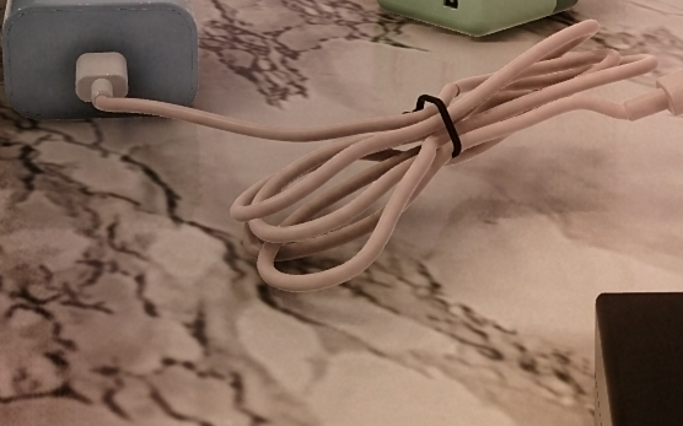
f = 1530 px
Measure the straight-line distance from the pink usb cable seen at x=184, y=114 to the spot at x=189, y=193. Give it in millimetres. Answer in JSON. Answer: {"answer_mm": 17}
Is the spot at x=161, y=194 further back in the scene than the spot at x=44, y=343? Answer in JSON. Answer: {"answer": true}
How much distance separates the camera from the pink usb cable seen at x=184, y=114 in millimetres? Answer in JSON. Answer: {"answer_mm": 298}
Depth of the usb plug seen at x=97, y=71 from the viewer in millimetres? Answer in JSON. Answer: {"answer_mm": 322}
